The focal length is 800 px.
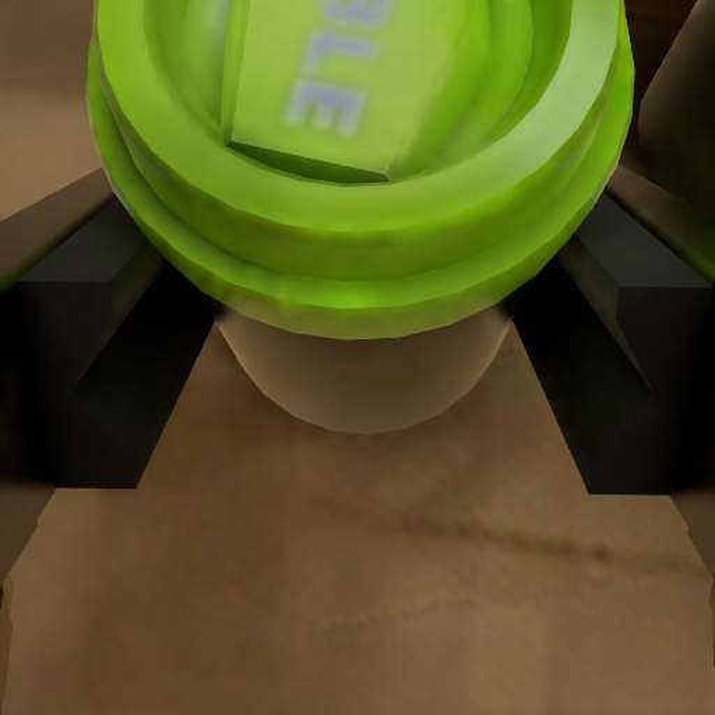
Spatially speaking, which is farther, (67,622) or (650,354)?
(67,622)

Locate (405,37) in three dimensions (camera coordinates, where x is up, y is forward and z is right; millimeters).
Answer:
(26, 66, 4)

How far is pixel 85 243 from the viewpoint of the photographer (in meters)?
0.07

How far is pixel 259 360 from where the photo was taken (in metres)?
0.10

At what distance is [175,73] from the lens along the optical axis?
0.07 meters

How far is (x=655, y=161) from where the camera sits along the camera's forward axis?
167 mm

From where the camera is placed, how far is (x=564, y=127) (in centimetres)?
6.3

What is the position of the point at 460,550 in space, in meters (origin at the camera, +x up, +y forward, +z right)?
(-0.037, 0.151, 0.019)

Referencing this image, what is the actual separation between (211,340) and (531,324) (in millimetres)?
81

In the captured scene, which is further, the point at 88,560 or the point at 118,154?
the point at 88,560

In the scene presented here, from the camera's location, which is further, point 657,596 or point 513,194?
point 657,596

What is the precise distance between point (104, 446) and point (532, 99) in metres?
0.05

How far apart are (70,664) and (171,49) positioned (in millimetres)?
119

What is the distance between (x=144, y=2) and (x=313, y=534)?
0.349 feet

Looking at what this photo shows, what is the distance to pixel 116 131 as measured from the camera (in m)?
0.07

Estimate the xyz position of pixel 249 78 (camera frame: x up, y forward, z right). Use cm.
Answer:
(2.3, 6.5, -0.9)

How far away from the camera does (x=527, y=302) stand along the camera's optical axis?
106mm

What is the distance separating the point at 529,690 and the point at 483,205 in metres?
0.11

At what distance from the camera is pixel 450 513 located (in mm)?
153

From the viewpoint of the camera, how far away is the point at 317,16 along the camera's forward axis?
0.218 feet
